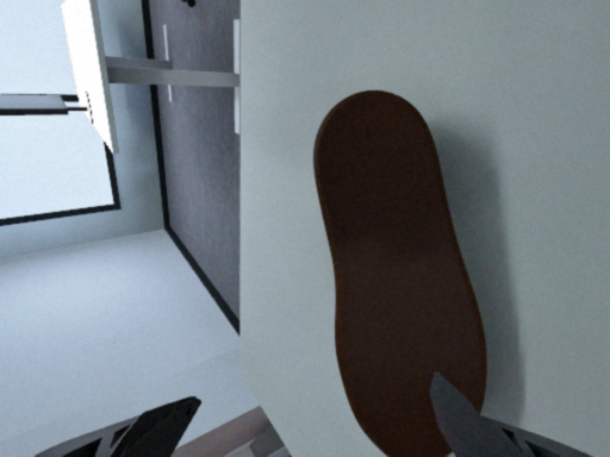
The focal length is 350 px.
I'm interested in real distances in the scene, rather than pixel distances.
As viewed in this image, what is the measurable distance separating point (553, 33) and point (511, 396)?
0.648ft

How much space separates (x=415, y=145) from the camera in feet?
0.623

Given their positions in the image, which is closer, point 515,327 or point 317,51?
point 515,327

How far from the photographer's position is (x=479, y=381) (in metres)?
0.203

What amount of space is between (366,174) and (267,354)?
0.394 m

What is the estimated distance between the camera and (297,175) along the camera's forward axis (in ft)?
1.189

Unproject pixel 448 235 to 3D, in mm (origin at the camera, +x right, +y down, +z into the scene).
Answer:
(78, 4, 194)

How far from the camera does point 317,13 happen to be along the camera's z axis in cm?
29.2

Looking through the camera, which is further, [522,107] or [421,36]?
[421,36]

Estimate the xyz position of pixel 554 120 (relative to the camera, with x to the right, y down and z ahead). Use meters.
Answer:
(0.119, -0.051, 0.169)

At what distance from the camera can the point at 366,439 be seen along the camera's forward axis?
348mm

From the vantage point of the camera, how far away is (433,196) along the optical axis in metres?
0.192

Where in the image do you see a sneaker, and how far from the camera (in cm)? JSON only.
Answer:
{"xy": [363, 148], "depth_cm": 19.4}

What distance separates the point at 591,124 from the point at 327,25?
0.205 metres

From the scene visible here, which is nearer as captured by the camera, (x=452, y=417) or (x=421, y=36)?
(x=452, y=417)

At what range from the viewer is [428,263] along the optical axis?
0.197 metres

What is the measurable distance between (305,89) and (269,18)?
92 mm

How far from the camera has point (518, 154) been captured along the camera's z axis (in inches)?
7.26
